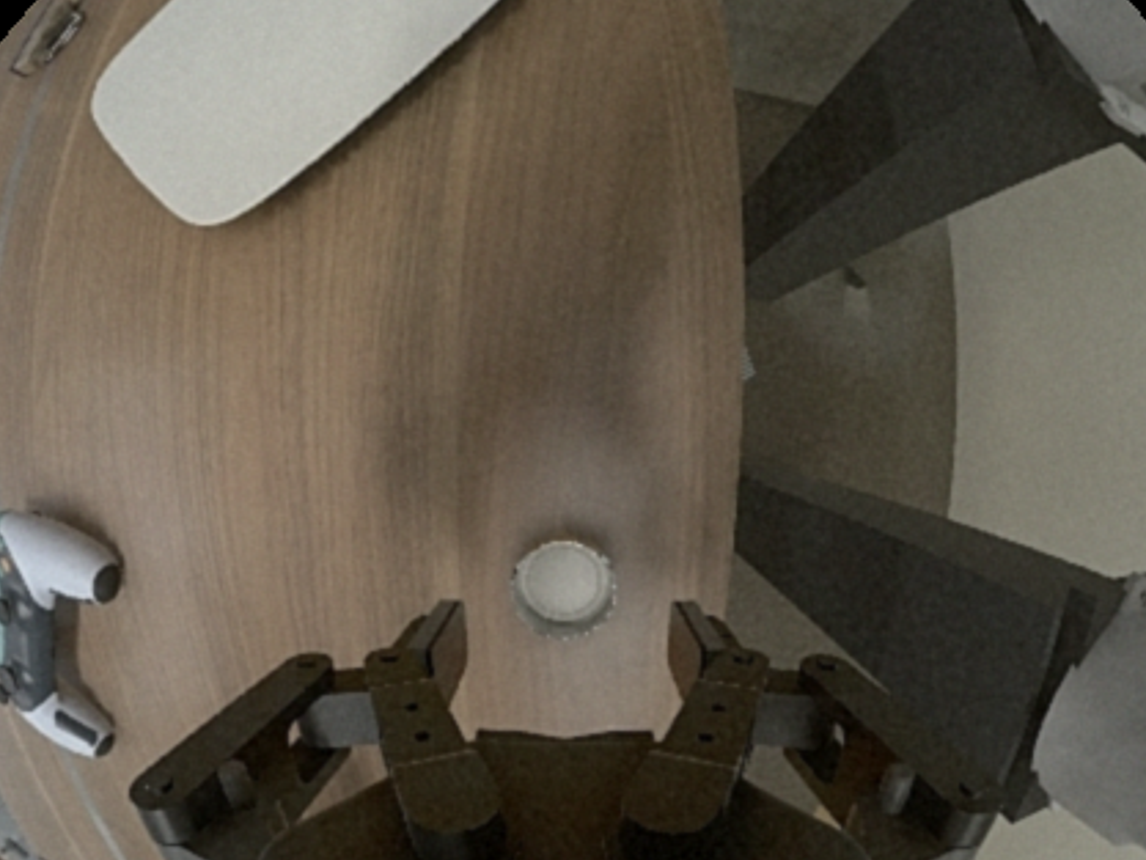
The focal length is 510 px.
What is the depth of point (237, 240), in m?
0.170
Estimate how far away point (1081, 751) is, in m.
0.176
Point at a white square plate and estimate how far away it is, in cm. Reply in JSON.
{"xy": [193, 75], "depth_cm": 14.2}
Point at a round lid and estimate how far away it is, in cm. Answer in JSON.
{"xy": [567, 586], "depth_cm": 19.9}
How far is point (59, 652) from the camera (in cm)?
20.5
